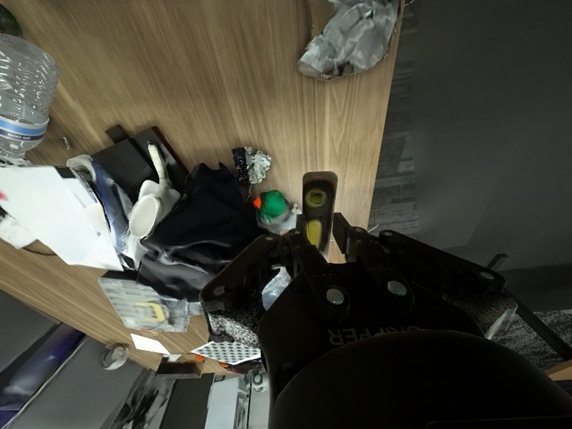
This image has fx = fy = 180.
Query: how far the white round disc located at x=142, y=217 from gripper fingers
Answer in centimetres. Answer in JSON.
Result: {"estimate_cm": 34.5}
Query: fingertips to the green toy, forward component along the approach axis only? Answer in centimetres. Answer in JSON.
Result: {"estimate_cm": 23.0}
Query: The green toy sits on which side of the fingers, left or right? Answer in JSON.
Result: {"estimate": "left"}
